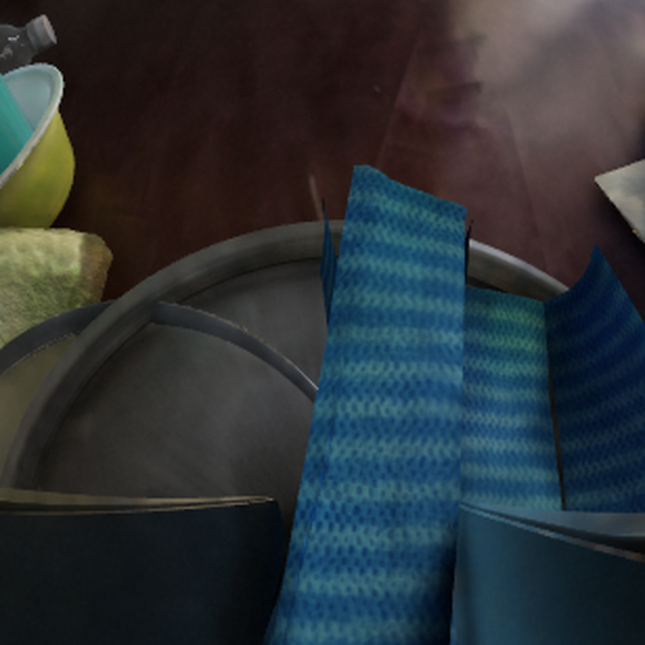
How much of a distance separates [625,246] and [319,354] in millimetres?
174

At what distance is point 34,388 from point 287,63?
0.252 meters

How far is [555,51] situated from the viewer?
0.915ft

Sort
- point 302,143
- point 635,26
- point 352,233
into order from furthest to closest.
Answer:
point 635,26 > point 302,143 > point 352,233

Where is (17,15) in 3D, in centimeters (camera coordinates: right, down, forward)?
(-37.1, -34.5, 44.5)

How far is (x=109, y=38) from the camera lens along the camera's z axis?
1.187ft

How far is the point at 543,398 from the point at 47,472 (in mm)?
127

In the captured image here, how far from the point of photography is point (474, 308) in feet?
0.378

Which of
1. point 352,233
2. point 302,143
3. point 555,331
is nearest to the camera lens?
point 352,233

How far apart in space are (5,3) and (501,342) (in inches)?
28.49

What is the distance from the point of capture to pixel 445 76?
0.277m

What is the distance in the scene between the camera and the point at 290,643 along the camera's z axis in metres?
0.057

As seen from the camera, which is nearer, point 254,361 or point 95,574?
point 95,574

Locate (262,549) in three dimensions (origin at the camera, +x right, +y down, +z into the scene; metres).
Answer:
(-0.010, 0.035, 0.072)

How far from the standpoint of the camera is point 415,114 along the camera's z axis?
0.868 ft

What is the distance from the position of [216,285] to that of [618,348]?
0.104 meters

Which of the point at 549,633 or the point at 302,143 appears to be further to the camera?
the point at 302,143

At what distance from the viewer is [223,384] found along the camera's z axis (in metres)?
0.122

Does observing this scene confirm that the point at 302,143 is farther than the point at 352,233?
Yes

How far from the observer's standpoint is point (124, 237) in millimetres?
256

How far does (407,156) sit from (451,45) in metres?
0.111

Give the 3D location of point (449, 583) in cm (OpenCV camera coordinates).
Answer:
(1.6, 3.5, 6.0)

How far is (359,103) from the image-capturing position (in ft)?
0.900
